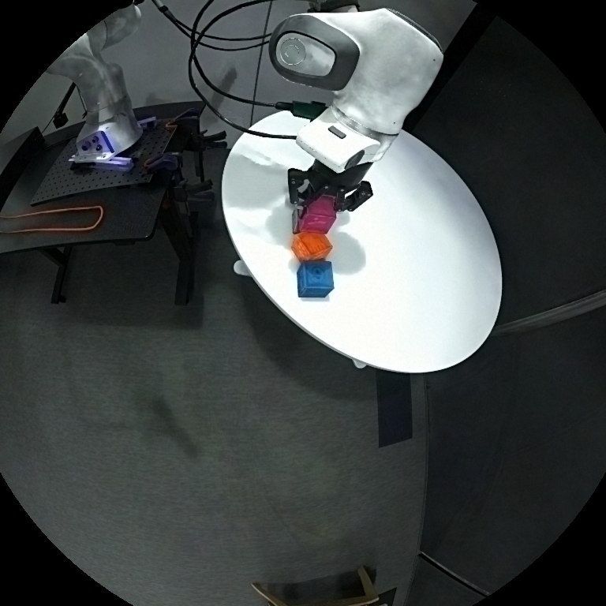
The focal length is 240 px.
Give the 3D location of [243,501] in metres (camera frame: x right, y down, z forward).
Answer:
(-0.300, 0.999, 0.886)

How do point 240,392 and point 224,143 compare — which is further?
point 240,392

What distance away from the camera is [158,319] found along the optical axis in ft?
3.465

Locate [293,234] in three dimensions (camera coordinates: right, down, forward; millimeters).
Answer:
(-21, -145, 495)

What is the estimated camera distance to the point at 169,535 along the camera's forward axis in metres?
0.703

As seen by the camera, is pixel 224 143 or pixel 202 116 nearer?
pixel 224 143

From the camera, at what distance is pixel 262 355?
1.134 metres

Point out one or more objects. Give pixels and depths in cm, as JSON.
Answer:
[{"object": "blue block", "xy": [316, 282], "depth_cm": 41.7}]

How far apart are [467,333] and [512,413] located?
61.7 cm

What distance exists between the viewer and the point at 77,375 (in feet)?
2.760

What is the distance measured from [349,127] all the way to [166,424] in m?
1.274

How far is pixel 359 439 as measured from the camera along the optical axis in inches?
43.89

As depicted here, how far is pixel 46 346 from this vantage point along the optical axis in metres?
0.807

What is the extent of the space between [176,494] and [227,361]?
78.8cm

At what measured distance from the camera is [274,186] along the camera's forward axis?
0.524 meters

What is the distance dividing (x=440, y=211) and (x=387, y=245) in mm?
320

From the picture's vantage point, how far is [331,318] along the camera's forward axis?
0.459 meters

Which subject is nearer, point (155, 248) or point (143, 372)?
point (143, 372)
